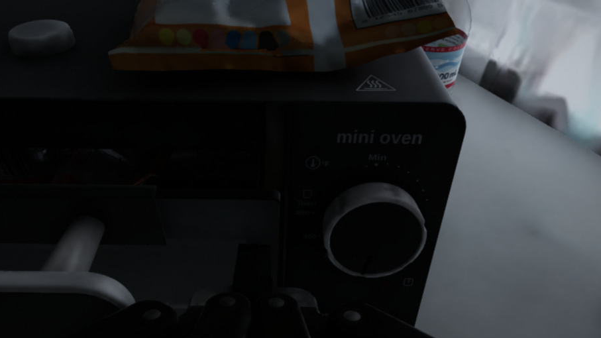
Q1. Before grasping the white disc at (40,30), should you move the gripper right? (Y/N)
A1. N

Q2. For the surface at (303,238), what's the left/right correction for the gripper?
A2. right by 0.8 in

Q3. Report the horizontal and vertical correction that brings the gripper in line with the surface at (162,162).
A3. left by 2.4 in, up by 0.2 in

Q4. how much do i slide the jaws over and up or down so they're lined up on the surface at (260,108)
A4. right by 0.1 in, up by 2.0 in

